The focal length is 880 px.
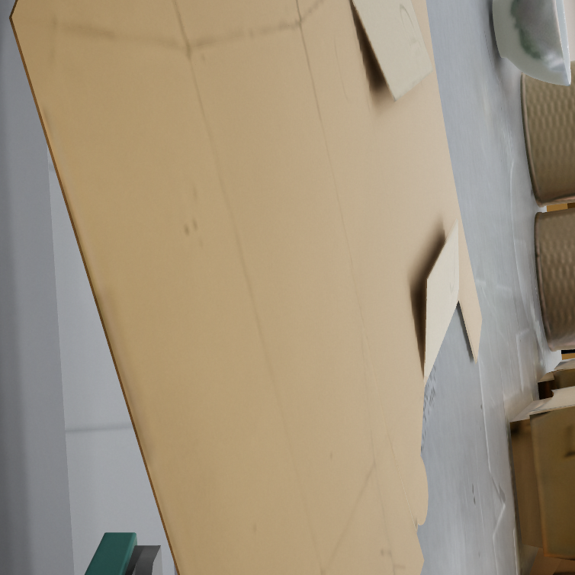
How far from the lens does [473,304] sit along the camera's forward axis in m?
0.43

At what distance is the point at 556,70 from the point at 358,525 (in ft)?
1.56

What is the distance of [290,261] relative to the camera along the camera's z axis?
8.09 inches

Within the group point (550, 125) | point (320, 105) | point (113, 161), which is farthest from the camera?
point (550, 125)

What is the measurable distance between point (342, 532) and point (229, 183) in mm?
95

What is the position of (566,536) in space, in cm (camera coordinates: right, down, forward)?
(15.5, 13.8, 48.2)

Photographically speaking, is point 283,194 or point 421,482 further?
point 421,482

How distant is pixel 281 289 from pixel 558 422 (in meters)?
0.33

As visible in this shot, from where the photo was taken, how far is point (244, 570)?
166 mm

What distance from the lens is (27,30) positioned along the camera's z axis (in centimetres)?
12.3

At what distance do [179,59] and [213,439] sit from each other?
0.07 meters

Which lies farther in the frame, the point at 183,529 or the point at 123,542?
the point at 183,529

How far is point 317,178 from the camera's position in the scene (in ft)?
0.75

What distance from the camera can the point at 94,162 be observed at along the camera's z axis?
0.13 meters

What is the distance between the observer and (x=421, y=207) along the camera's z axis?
0.34 m

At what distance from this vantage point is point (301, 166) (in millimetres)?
219

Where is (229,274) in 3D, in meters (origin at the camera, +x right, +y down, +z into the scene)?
(-0.011, -0.002, 0.174)
